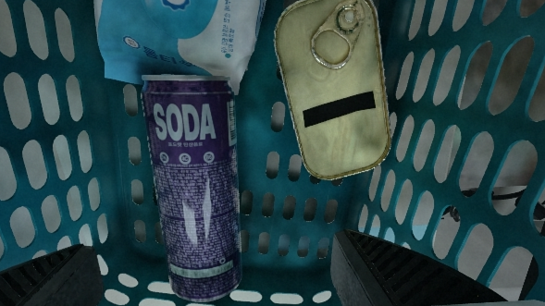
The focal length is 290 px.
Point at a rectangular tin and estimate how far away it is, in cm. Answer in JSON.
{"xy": [332, 110], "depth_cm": 17.3}
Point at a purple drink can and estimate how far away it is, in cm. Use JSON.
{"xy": [197, 197], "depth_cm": 18.3}
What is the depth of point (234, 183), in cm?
20.0
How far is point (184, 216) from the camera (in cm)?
18.7
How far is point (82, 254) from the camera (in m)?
0.109
